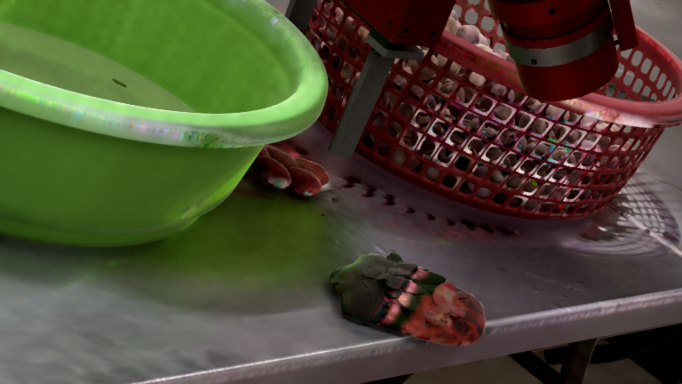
Please report the distance between the lens and the red plastic basket near (600,108). -> Looking through the camera, the red plastic basket near (600,108) is about 1.45 m away.
How far does pixel (661,380) lie from the point of view of this shot? -> Looking through the camera, pixel (661,380) is about 2.85 m away.
Less than 1 m between the lens and pixel (396,147)? -> no
Depth to pixel (559,155), please. -> The range from the camera to pixel (559,155) is 1.51 m.
Camera-to-pixel (146,68) range? -> Measured from the camera, pixel (146,68) is 1.44 m away.
From the viewpoint of this shot, is pixel (312,178) under 1 m away? -> no
From this vantage point, how far off is pixel (103,212)? -> Pixel (103,212) has a depth from the camera of 1.18 m.
